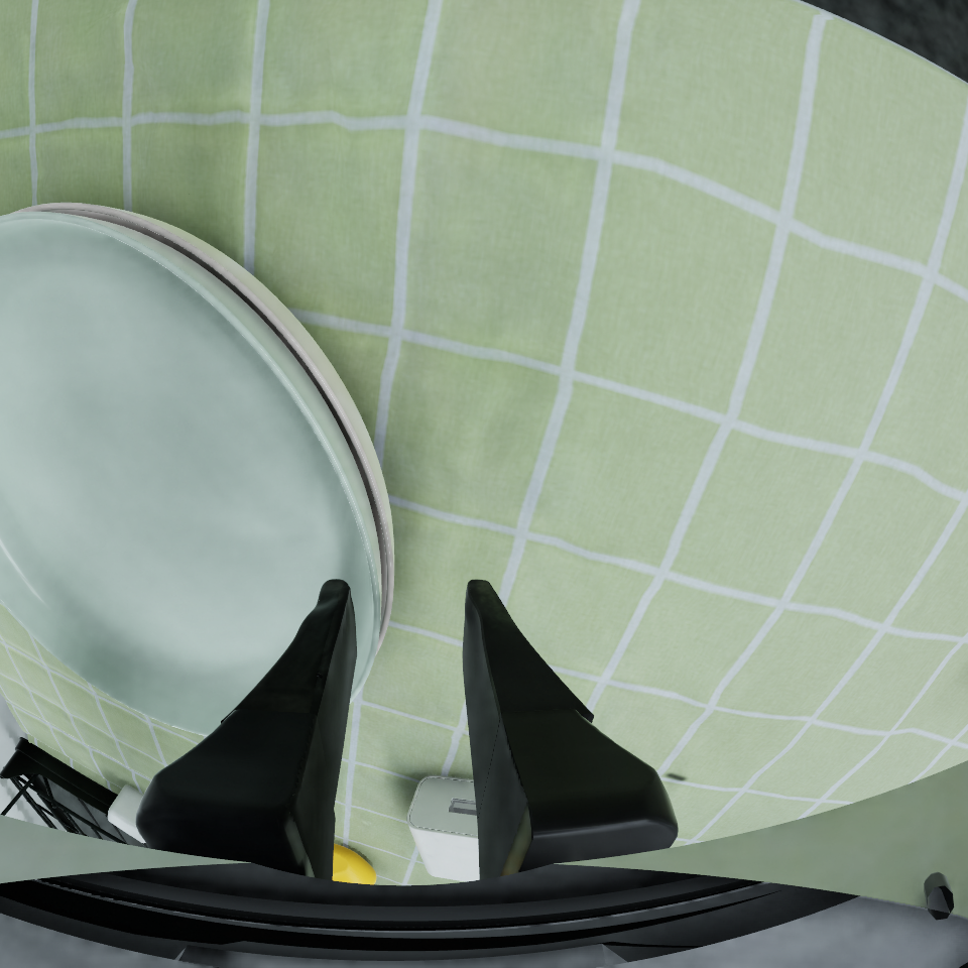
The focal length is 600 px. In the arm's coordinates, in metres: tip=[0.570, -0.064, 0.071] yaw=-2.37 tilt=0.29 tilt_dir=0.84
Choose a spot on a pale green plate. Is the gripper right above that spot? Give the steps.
Pale green plate: at (84, 436)
Where the gripper would land: (436, 519)
Error right in the image ≈ -0.108 m
Error up in the image ≈ 0.017 m
Image right, in the arm's axes = (cos(yaw), sin(yaw)) = (cos(-2.37), sin(-2.37)) = (-0.717, -0.697)
Image up, in the arm's axes = (-sin(yaw), cos(yaw)) = (0.697, -0.717)
Move = error right × image right + error up × image up = -0.108 × (-0.717, -0.697) + 0.017 × (0.697, -0.717) = (0.089, 0.063) m
Goal = tip + move = (0.570, -0.064) + (0.089, 0.063) = (0.659, -0.001) m
Distance to move = √(0.089² + 0.063²) = 0.109 m
Lined up (within 0.02 m)? 0.109 ≥ 0.02, so no
